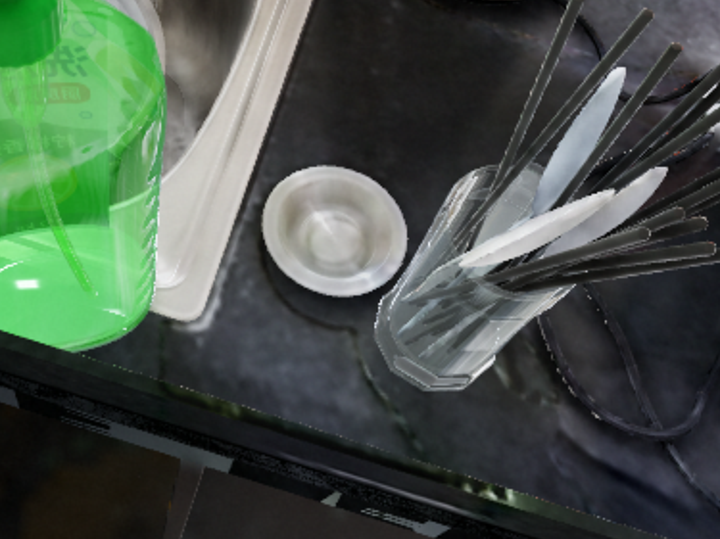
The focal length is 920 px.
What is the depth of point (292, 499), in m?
1.174
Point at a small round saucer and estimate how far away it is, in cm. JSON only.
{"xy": [325, 250], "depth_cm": 54.9}
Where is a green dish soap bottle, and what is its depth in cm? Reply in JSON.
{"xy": [68, 183], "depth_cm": 34.7}
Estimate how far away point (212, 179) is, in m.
0.577
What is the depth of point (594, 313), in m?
0.566
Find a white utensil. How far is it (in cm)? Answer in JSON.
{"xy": [528, 240], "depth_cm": 34.5}
